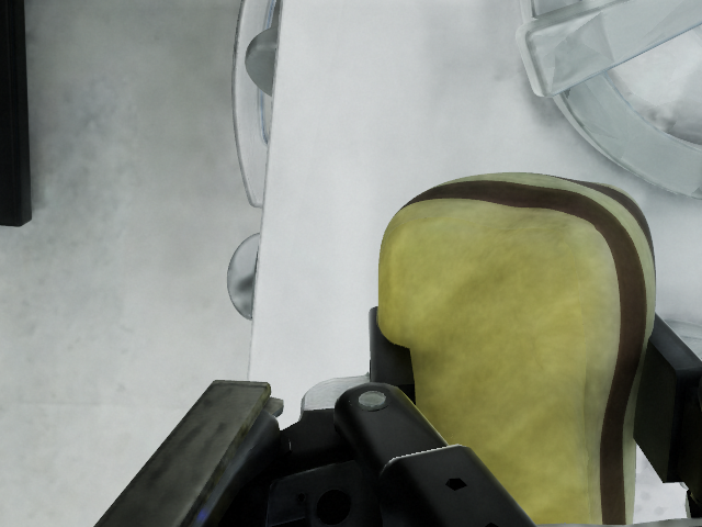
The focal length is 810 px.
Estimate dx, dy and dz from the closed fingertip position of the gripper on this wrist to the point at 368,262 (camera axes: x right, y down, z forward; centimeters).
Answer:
(-2.6, -1.6, 6.6)

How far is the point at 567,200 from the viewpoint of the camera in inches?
5.53

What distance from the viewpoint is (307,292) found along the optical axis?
242 mm

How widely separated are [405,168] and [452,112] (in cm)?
2.0

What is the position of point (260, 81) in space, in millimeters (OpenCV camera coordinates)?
(-30, -61, 273)

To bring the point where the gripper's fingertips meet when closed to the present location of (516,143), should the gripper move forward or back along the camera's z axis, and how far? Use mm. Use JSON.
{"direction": "forward", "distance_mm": 54}

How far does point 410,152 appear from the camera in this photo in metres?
0.23

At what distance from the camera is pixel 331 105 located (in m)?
0.22

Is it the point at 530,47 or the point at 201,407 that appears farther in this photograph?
the point at 530,47

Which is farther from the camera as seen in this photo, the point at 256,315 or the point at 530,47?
the point at 256,315

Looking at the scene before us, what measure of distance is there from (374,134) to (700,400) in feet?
0.41

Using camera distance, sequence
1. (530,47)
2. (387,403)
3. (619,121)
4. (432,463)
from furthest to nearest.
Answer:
(619,121) > (530,47) > (387,403) > (432,463)

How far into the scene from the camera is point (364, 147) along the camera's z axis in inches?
8.96

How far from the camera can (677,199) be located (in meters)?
0.23

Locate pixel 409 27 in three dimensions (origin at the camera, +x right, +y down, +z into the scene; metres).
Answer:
(0.016, -0.063, 0.217)

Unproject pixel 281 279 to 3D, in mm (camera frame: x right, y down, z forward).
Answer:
(-21, 5, 241)

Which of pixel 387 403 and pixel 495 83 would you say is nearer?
pixel 387 403

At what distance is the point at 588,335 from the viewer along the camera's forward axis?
0.14m

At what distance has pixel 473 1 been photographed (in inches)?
8.45

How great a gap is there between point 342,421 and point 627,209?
6.5 centimetres

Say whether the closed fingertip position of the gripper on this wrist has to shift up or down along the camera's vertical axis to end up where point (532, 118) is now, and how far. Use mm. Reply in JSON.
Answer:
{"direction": "up", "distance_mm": 56}

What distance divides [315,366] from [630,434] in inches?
4.55

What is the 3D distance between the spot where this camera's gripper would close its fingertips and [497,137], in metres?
0.07

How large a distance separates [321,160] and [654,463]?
122mm

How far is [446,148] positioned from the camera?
8.97 inches

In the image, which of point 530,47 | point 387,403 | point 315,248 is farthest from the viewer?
point 315,248
